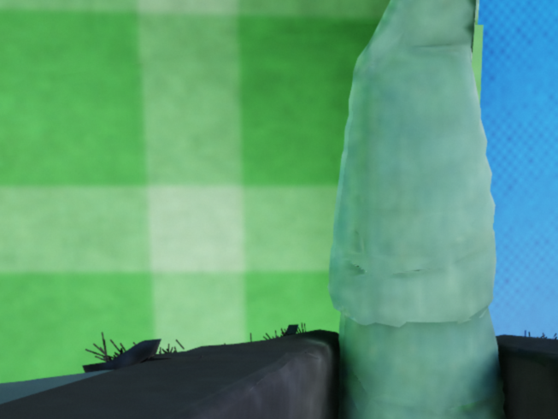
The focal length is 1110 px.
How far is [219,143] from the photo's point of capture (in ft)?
0.546

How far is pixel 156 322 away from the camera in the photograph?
0.176 meters

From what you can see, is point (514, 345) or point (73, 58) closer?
point (514, 345)

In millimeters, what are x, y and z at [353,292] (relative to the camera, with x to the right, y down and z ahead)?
(6, 6, 87)

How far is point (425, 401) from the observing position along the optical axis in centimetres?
8.1

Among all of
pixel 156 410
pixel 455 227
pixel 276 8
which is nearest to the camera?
pixel 156 410

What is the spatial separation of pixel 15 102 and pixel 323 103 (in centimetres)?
4.5

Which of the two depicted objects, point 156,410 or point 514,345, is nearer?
point 156,410

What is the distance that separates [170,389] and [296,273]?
0.122 m

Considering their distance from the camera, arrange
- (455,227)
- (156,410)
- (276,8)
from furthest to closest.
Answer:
(276,8), (455,227), (156,410)

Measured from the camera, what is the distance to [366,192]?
0.088m

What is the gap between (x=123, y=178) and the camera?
0.553 ft

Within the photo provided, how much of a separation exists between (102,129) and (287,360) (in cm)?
10.1

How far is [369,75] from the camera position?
0.097m

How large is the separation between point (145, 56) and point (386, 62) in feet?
0.234

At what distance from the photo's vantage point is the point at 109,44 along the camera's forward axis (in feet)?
0.533

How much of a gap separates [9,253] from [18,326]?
12 millimetres

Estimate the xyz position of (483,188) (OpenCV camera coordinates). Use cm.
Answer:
(1.6, -0.2, 8.8)

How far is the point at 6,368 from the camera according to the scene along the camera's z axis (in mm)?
179

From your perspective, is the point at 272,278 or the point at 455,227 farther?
the point at 272,278

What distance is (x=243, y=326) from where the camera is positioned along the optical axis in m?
0.175

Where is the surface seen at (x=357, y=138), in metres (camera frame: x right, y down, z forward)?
(0.007, -0.006, 0.093)
